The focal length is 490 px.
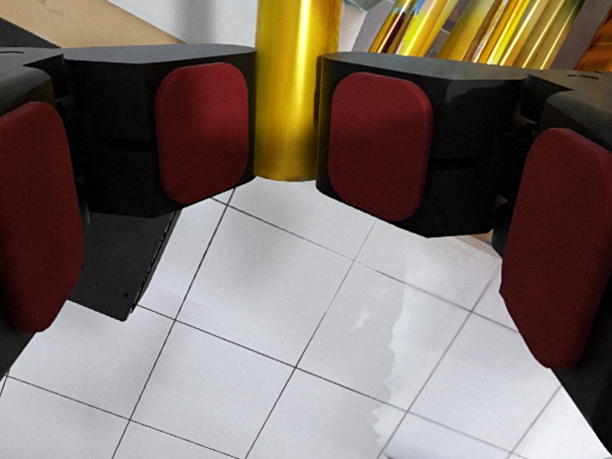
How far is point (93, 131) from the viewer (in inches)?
4.48

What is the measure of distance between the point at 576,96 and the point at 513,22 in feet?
0.900

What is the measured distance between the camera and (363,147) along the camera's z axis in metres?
0.121

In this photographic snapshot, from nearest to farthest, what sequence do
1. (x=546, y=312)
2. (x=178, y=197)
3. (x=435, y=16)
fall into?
(x=546, y=312) < (x=178, y=197) < (x=435, y=16)

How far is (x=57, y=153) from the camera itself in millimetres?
82

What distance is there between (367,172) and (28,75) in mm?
76

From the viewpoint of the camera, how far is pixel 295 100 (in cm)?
13.6

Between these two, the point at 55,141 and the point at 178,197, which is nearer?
the point at 55,141

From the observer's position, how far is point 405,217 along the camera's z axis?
0.118 metres

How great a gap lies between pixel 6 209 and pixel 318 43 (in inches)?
3.67

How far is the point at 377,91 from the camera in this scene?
0.370 feet

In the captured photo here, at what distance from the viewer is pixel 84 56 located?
11.1 cm

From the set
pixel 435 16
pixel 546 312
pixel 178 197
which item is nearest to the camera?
pixel 546 312

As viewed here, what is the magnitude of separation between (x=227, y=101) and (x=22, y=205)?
0.221 feet

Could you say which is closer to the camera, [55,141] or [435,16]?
[55,141]

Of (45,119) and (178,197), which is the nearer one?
(45,119)

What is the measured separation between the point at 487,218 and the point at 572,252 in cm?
5.4

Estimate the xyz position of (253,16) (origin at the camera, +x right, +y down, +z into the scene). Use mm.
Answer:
(-39, -158, 354)

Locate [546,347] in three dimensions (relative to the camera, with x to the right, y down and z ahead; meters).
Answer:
(0.036, 0.018, 0.075)

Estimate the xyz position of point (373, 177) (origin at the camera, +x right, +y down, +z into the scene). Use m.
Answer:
(0.017, -0.013, 0.121)

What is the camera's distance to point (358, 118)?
4.71 inches

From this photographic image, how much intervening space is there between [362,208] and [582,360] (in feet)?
0.220

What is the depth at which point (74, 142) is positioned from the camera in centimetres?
11.0
